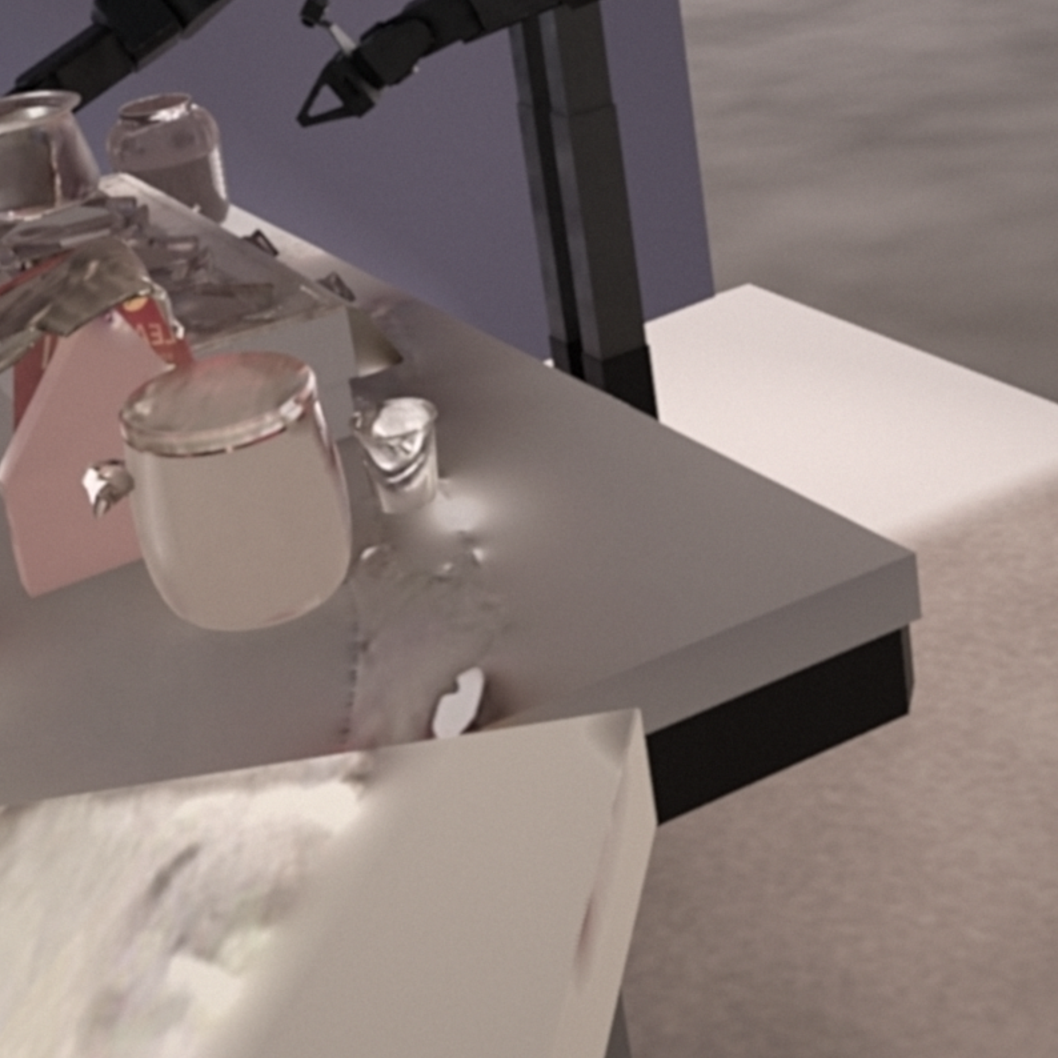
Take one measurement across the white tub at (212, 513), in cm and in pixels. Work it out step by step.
Physical size ≈ 17.6 cm
Opposite edges: (140, 546), (347, 499)
Size in pixels = sqrt((347 - 140)^2 + (546 - 499)^2) = 212 px
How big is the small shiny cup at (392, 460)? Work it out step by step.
Physical size ≈ 10.7 cm
Opposite edges: (392, 400), (392, 512)
Size in pixels = 512 - 400 = 112 px
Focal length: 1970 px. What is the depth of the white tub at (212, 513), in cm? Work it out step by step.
Distance = focal length * physical size / size in pixels = 1970 * 17.6 / 212 = 163.5 cm
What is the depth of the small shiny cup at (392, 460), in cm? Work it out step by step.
Distance = focal length * physical size / size in pixels = 1970 * 10.7 / 112 = 188.2 cm
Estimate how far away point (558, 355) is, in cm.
280.5
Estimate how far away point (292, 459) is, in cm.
159.4
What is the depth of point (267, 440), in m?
1.581
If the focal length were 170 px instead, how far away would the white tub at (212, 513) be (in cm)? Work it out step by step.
Distance = focal length * physical size / size in pixels = 170 * 17.6 / 212 = 14.1 cm
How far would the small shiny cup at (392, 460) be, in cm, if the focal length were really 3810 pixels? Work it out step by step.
Distance = focal length * physical size / size in pixels = 3810 * 10.7 / 112 = 364.0 cm
